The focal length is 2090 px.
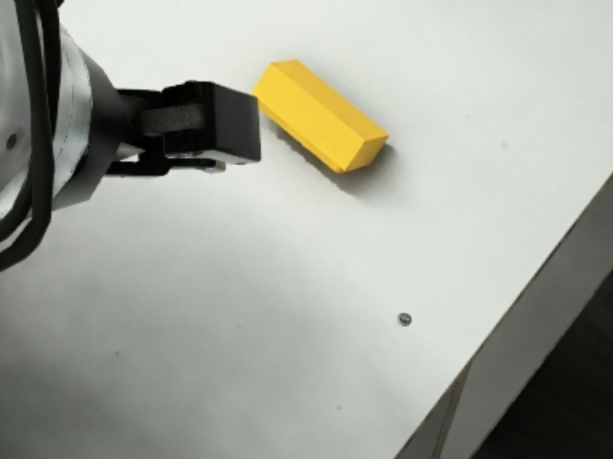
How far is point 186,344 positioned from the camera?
102.1 cm

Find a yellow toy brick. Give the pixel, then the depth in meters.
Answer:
(287, 101), 1.047 meters

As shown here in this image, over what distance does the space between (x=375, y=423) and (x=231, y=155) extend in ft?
0.785

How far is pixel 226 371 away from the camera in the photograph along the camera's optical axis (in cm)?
101.7

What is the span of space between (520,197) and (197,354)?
0.608ft

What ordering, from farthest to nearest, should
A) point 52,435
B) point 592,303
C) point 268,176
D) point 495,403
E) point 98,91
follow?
point 592,303 > point 495,403 > point 268,176 > point 52,435 > point 98,91

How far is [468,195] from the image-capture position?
106.4 cm

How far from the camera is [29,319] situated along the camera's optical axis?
1023mm

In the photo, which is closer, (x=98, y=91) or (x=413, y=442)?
(x=98, y=91)

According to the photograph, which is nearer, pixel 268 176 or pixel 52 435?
pixel 52 435

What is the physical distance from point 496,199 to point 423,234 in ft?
0.142

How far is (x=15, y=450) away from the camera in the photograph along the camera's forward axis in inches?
39.15

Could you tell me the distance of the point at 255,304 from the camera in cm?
103.2

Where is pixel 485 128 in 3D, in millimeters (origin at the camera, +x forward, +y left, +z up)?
(1081, -93, 52)

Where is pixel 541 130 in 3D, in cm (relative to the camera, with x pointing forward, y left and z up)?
(108.2, -12.2, 5.1)

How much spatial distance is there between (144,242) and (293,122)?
0.096 metres

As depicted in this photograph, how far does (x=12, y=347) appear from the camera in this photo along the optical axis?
101.6 cm

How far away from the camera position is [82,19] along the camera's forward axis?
109.5 cm
